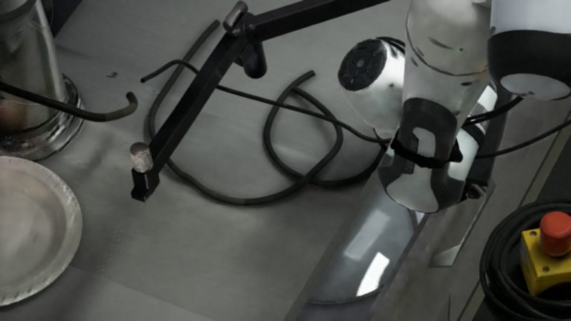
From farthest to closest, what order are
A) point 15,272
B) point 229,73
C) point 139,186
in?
point 229,73, point 15,272, point 139,186

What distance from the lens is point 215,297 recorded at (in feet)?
7.94

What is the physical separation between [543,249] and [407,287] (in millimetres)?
234

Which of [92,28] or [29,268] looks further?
[92,28]

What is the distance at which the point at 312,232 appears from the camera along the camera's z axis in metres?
2.48

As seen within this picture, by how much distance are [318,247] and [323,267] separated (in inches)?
1.19

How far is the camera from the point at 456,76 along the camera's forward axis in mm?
2067

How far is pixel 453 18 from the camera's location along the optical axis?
197.6 cm

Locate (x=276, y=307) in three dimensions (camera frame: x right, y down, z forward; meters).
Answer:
(-0.010, 0.174, 2.407)

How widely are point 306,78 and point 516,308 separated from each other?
47.6 centimetres

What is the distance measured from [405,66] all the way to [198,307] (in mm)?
458

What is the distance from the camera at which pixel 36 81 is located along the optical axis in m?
2.48

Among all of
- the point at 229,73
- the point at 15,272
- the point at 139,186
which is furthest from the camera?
the point at 229,73

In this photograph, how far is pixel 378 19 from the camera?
2.71 metres

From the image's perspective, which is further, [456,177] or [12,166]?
[12,166]

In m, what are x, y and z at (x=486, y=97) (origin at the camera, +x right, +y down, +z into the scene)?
(0.228, -0.071, 2.299)

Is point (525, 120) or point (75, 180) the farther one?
point (525, 120)

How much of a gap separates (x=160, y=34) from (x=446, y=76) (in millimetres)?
723

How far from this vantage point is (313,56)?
267.5cm

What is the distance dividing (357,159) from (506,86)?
2.095 ft

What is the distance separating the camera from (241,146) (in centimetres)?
257.7

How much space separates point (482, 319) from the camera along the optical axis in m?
2.34

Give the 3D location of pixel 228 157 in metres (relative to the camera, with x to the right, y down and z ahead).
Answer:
(-0.072, -0.004, 2.565)
